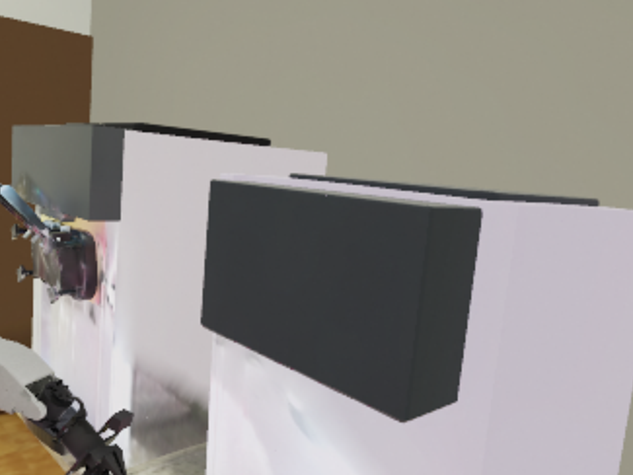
The real-world distance between point column 184, row 401 and point column 176, row 345 is approximately 0.5 ft.
Point column 84, row 185 lies at roughly 3.6 ft from the camera.
Relative to the camera, point column 121, row 254 sits at a depth of 3.7 ft.
